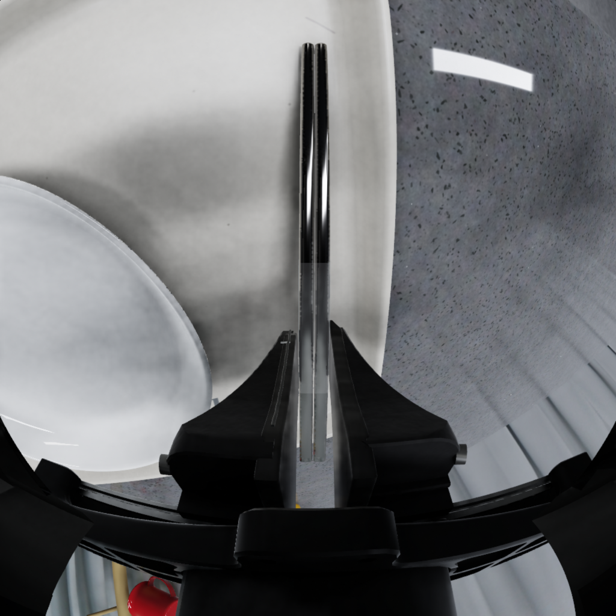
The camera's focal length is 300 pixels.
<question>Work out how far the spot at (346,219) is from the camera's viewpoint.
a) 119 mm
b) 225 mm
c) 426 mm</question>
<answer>a</answer>
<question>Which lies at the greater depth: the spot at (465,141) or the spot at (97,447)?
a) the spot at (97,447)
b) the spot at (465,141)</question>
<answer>a</answer>
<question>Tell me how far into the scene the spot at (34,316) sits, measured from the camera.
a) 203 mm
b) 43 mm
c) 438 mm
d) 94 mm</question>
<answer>d</answer>
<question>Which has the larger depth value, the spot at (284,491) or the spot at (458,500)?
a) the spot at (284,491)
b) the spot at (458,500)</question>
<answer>b</answer>
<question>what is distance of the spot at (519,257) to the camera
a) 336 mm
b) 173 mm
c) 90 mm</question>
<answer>b</answer>
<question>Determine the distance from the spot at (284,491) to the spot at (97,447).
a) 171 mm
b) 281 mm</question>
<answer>a</answer>
